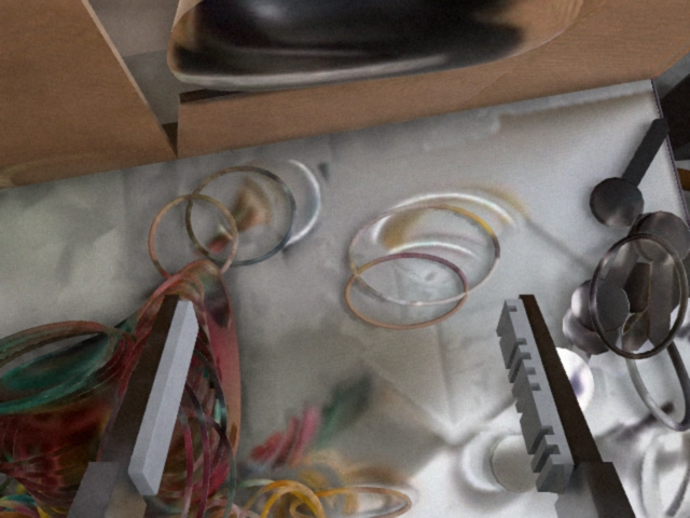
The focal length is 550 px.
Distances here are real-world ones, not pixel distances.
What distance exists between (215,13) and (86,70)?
0.035 m

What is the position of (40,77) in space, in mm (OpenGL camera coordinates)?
(-67, 40, -121)

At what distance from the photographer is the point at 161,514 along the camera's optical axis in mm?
160

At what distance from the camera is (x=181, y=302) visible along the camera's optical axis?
0.133 metres

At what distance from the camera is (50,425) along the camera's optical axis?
0.533ft

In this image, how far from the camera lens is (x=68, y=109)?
0.451 feet

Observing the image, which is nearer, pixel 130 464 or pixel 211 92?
pixel 130 464

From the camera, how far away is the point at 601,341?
6.69 inches

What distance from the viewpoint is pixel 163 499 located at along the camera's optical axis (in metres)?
0.159

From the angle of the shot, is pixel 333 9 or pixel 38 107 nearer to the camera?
pixel 333 9

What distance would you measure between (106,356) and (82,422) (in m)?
0.021

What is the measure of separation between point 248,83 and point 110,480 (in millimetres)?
89

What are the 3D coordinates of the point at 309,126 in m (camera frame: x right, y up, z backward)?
(-0.011, 0.042, -0.175)

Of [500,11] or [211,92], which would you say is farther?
[211,92]

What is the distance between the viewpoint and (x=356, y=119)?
17.5cm

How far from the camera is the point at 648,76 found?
18.5 centimetres

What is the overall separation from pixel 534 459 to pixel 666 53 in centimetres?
13.4
